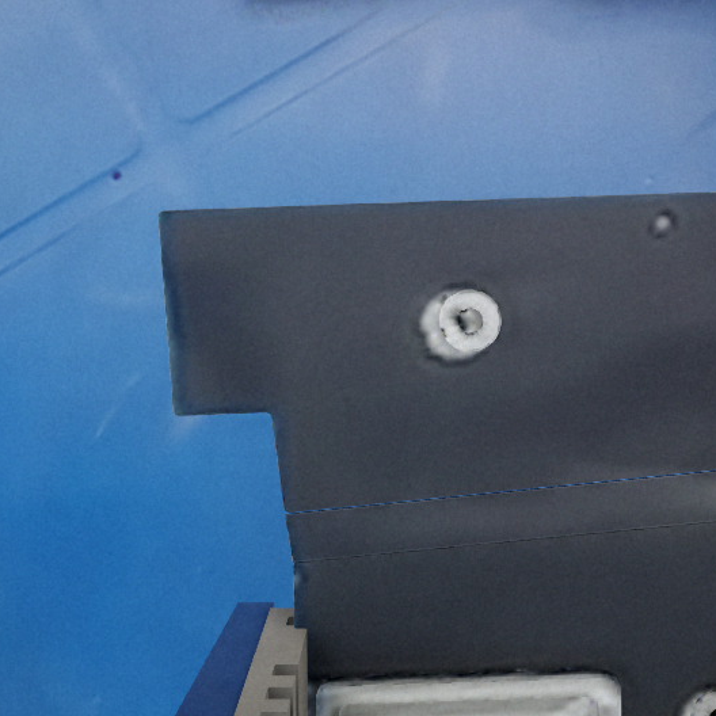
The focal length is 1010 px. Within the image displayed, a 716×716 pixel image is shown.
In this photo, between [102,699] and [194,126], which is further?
[102,699]

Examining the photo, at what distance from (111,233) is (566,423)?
0.160m

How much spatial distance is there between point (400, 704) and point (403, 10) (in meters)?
0.165

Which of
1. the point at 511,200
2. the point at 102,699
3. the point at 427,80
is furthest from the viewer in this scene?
the point at 102,699

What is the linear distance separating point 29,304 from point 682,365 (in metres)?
0.177

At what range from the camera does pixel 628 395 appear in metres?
0.092

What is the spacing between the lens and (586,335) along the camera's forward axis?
9.2cm

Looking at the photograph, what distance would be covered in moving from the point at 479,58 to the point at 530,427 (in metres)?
0.147

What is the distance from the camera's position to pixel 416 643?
0.312 feet

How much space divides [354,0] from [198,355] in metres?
0.149

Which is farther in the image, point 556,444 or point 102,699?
point 102,699

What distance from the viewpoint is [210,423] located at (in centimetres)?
23.6

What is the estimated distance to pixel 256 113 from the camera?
224mm

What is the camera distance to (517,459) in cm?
9.3

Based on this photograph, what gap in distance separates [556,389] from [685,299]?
0.047ft

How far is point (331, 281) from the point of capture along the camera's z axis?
0.092 meters

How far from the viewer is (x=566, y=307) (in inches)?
3.59

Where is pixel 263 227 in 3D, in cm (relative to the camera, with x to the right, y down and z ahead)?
(-0.8, -1.2, 9.1)

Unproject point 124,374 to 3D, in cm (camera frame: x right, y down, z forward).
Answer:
(-5.3, 0.4, 23.5)

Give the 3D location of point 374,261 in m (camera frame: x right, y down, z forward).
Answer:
(0.002, -0.009, 0.091)

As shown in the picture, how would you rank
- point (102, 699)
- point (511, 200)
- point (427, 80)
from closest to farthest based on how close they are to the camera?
1. point (511, 200)
2. point (427, 80)
3. point (102, 699)

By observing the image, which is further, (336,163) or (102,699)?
(102,699)

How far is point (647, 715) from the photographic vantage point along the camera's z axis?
95 mm
